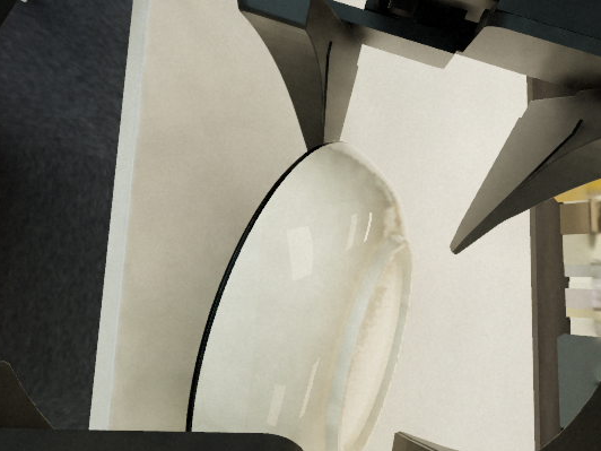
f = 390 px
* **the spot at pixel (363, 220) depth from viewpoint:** 14 cm
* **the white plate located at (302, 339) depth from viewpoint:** 12 cm
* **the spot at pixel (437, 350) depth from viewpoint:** 38 cm
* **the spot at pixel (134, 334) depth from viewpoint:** 16 cm
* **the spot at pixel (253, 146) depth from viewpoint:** 21 cm
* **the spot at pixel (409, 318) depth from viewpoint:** 34 cm
